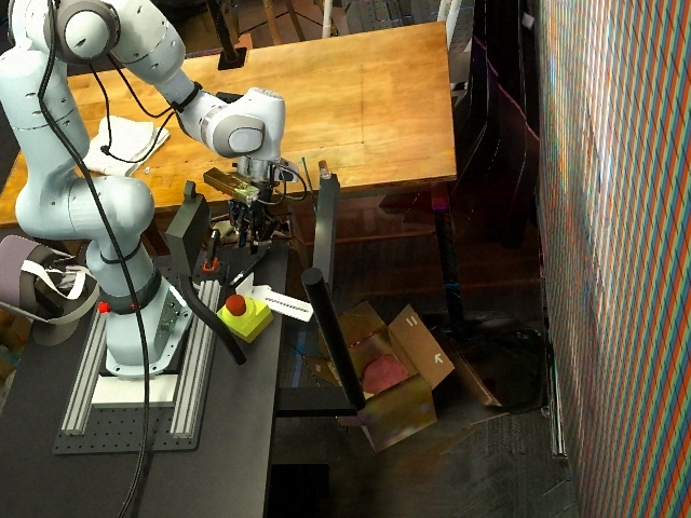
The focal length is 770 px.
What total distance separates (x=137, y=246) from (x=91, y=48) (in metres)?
0.403

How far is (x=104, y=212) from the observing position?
4.159ft

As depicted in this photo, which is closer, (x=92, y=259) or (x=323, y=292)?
(x=323, y=292)

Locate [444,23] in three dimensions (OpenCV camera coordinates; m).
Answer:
(0.270, -0.645, 2.119)

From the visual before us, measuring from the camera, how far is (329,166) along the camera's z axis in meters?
1.847

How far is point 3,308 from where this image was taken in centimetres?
158.1

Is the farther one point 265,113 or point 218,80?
point 218,80

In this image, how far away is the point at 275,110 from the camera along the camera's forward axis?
1.522 metres

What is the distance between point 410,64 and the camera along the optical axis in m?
2.035

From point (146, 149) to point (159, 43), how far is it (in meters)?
0.745

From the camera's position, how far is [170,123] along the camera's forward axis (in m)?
2.074

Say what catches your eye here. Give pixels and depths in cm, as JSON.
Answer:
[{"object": "white bracket", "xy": [243, 288], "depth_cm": 165.7}, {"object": "emergency stop button", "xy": [240, 319], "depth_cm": 155.1}, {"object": "headset", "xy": [15, 251], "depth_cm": 161.4}]

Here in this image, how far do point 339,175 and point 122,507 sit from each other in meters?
0.877

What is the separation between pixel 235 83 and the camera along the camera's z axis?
2.130 metres

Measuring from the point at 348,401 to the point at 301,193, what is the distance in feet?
1.809

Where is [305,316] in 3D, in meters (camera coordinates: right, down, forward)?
(-0.084, 0.120, 1.602)

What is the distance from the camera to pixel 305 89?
2.055 meters

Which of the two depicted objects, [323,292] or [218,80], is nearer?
[323,292]
